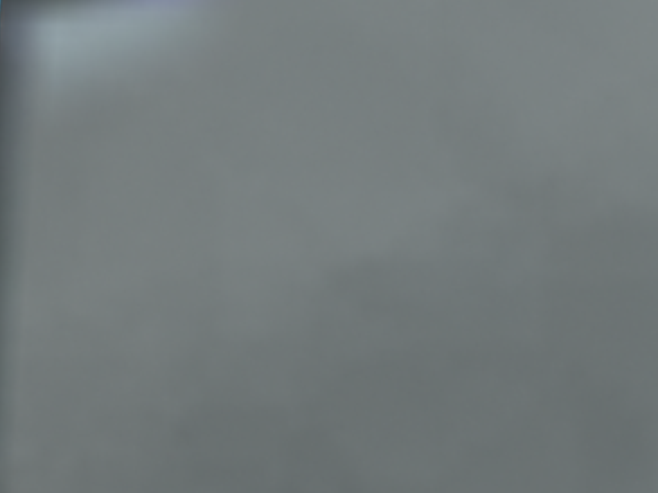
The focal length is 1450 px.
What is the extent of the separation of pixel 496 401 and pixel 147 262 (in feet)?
0.097

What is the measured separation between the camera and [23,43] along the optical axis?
12.0 centimetres

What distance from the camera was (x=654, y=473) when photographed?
0.109 meters

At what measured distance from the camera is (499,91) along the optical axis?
11.6 centimetres

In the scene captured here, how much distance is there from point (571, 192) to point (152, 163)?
0.034m

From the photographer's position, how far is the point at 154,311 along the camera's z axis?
0.374 ft

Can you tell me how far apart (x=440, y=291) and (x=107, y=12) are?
0.036 metres

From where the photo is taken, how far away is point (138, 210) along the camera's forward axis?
0.116m

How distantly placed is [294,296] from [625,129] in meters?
0.030

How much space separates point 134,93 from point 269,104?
11 millimetres

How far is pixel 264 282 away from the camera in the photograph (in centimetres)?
11.4

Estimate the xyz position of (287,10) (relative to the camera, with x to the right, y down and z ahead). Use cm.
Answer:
(-0.3, -1.9, 11.9)

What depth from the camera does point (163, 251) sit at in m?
0.115

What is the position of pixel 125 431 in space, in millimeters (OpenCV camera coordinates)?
(-16, 14, 112)

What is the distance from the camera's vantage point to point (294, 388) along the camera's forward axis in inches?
4.40

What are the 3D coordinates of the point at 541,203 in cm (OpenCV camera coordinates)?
(1.7, -0.3, 11.4)

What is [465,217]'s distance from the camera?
0.114 meters
